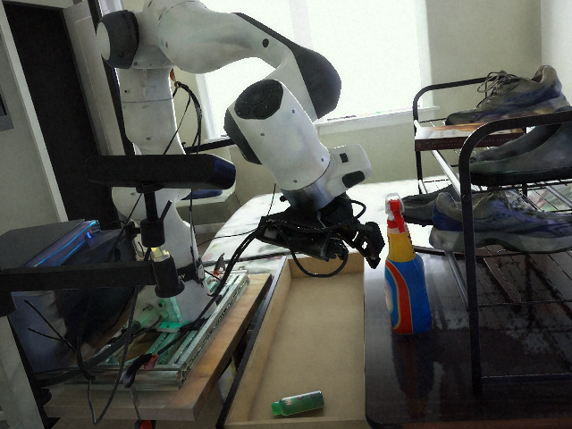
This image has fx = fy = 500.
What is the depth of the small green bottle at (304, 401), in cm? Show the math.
Actual size: about 10.0 cm
Opposite edges: (272, 409), (323, 397)
Size in the image = sqrt((323 - 272)^2 + (409 - 397)^2) = 52 px
Depth = focal length * actual size / size in the image = 500 * 10.0 / 52 = 96.2 cm
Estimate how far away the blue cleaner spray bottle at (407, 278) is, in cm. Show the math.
Actual size: about 7.4 cm
Opposite edges: (384, 281), (424, 276)
Size in the image = sqrt((424 - 384)^2 + (281 - 276)^2) = 40 px
Depth = focal length * actual size / size in the image = 500 * 7.4 / 40 = 92.5 cm
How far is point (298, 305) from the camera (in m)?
1.397
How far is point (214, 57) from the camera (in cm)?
82.4
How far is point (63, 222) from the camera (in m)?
1.414
